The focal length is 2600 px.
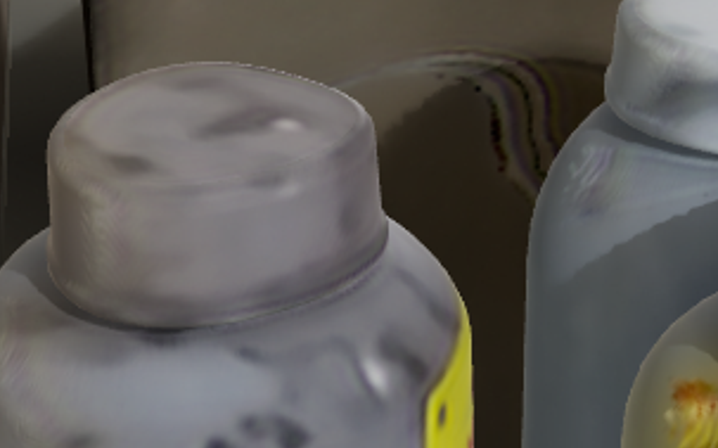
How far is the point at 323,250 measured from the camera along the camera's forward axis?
0.402 m

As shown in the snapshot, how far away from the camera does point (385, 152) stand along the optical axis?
1.879 ft

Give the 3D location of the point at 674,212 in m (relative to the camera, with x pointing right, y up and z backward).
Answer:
(0.053, 0.002, -0.442)

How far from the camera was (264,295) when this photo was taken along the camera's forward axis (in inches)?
15.68

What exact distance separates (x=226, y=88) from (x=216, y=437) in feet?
0.209

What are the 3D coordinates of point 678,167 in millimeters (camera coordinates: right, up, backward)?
(55, 10, -444)

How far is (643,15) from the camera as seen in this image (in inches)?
17.72

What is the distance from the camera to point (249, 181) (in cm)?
39.2

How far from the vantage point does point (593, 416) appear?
462 millimetres

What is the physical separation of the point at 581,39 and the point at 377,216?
0.163m

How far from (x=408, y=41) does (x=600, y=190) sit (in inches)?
4.71

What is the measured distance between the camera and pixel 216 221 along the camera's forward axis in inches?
15.39

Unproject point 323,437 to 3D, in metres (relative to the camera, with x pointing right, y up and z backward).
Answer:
(-0.005, -0.032, -0.392)

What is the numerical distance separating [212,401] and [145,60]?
0.586ft

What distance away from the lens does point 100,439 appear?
0.393m

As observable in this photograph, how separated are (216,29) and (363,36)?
0.032m

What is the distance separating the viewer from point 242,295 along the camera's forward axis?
1.303 ft
